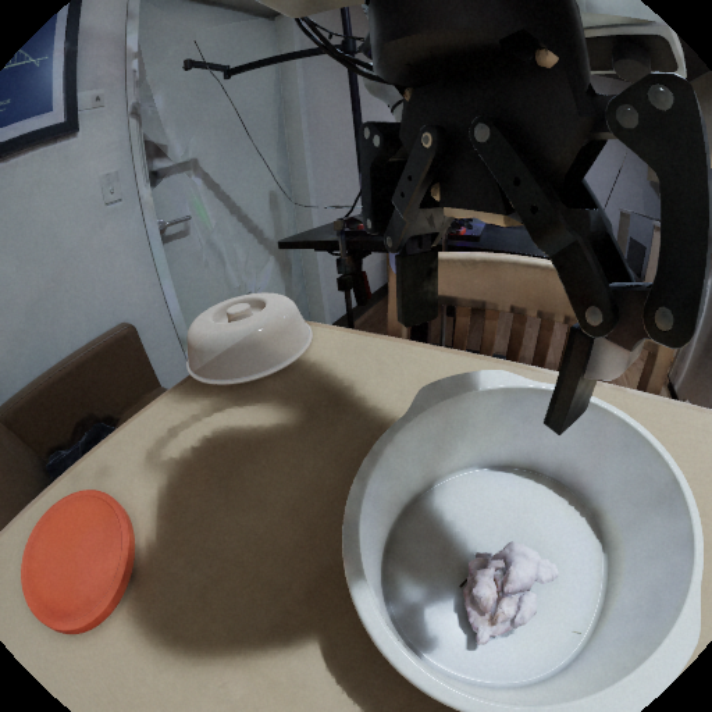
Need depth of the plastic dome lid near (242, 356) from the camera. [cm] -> 37.8 centimetres.
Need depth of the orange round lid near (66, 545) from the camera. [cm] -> 16.2 centimetres.
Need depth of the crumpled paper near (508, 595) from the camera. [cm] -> 12.9 centimetres.
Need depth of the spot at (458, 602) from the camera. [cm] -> 14.8 centimetres.
